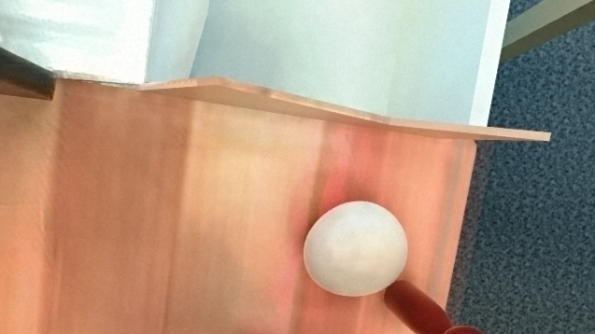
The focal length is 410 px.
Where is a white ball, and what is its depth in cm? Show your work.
Position in the image: (353, 251)
Endpoints: (303, 249), (407, 249)
Span in the image = 407 - 303 = 104 px
True span ≈ 4.0 cm
Depth = focal length * true span / span in the image = 410 * 4.0 / 104 = 15.8 cm
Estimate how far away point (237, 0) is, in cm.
30.1
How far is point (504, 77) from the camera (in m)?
0.699
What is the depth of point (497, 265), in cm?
73.4
